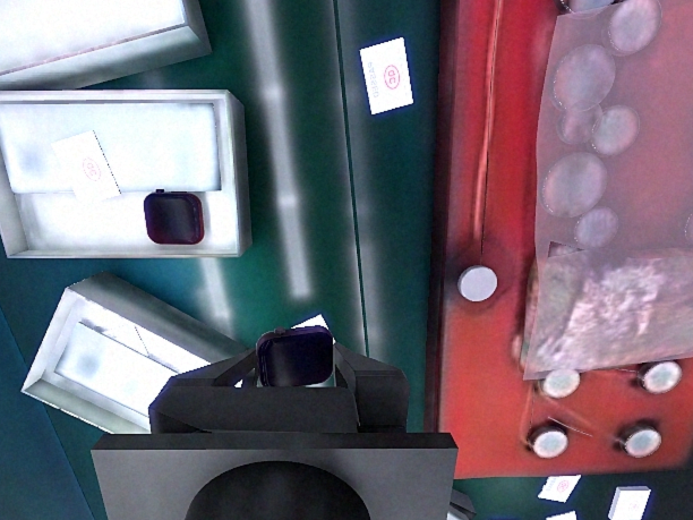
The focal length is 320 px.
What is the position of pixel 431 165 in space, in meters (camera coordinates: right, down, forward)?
(0.069, -0.078, 0.280)

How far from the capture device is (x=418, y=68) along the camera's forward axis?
0.259 m

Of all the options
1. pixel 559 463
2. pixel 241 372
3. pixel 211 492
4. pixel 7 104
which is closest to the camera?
pixel 211 492

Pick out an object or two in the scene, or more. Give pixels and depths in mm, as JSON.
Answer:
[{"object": "open white box", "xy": [181, 333], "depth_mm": 263}, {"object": "thin rectangular slab", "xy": [187, 160], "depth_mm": 224}, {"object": "loose puck", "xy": [480, 283], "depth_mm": 272}, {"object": "small white rectangle", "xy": [383, 79], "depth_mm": 257}, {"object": "pale rectangular slab", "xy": [142, 376], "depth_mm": 266}]

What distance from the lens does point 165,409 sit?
0.324 feet

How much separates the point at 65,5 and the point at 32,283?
231 mm

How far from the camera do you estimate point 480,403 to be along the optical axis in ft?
1.018

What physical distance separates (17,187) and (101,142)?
7.6cm

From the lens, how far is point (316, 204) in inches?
10.94

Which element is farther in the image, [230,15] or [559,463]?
[559,463]

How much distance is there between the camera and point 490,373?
0.302 m

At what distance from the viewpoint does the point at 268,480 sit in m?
0.080

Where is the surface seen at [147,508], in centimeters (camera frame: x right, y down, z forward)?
(-5.9, 7.3, 8.6)

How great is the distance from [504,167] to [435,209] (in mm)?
57

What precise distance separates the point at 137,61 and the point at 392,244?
0.242m

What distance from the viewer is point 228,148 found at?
230mm

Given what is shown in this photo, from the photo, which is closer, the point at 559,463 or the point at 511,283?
the point at 511,283

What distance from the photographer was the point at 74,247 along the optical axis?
23.6 centimetres
